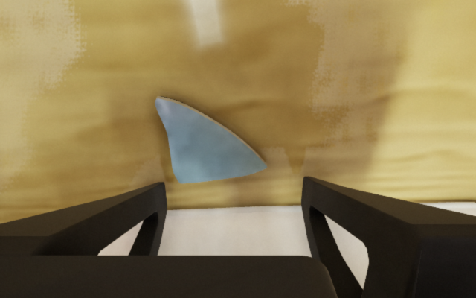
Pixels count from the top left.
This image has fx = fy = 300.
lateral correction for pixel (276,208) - Right
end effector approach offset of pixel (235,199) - 10 millimetres
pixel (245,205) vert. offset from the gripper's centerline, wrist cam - 15 millimetres down
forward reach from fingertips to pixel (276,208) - 9 millimetres
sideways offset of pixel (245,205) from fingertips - 6 millimetres to the right
